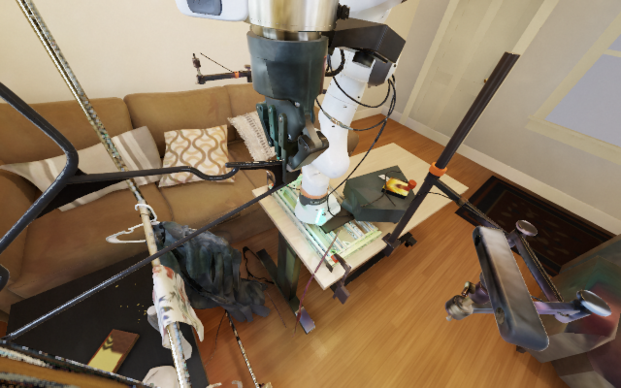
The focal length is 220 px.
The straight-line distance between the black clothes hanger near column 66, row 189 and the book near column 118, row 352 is 3ft.
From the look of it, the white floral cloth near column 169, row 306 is 2ft from the camera.
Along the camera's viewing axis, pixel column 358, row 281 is 5ft out.
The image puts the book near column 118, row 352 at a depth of 3ft.
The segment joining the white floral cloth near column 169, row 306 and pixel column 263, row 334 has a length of 3ft.
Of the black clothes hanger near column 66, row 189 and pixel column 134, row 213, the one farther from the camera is pixel column 134, row 213.
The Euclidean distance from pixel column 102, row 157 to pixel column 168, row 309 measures 4ft.
